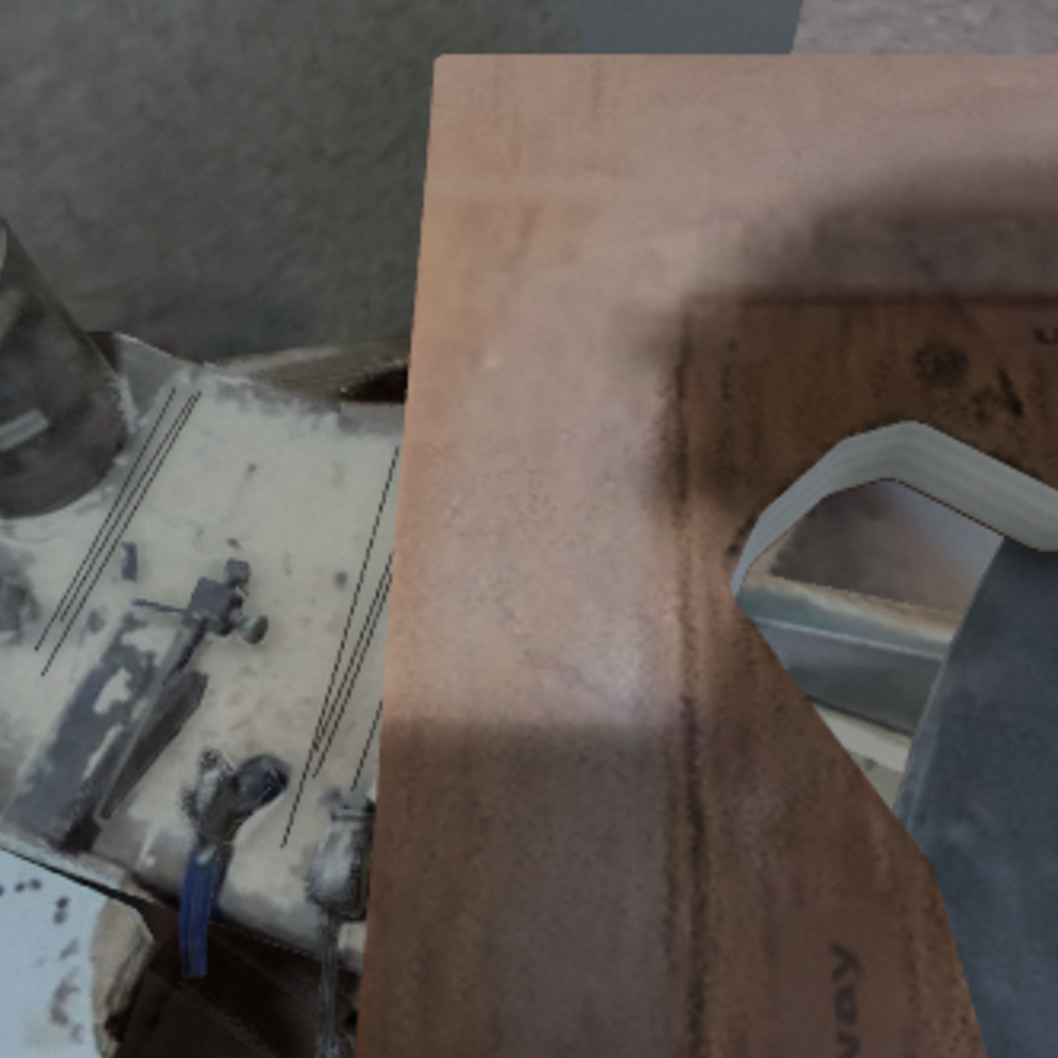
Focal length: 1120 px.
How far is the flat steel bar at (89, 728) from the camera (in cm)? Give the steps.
True size ≈ 9.7 cm
Edges: (41, 831), (126, 650)
Size in the image = √((126 - 41)² + (831 - 650)²) = 200 px
Distance from the camera = focal length × true size / size in the image = 1120 × 9.7 / 200 = 54.3 cm
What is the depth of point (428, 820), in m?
0.107
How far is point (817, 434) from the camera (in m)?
0.122
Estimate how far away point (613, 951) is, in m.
0.103
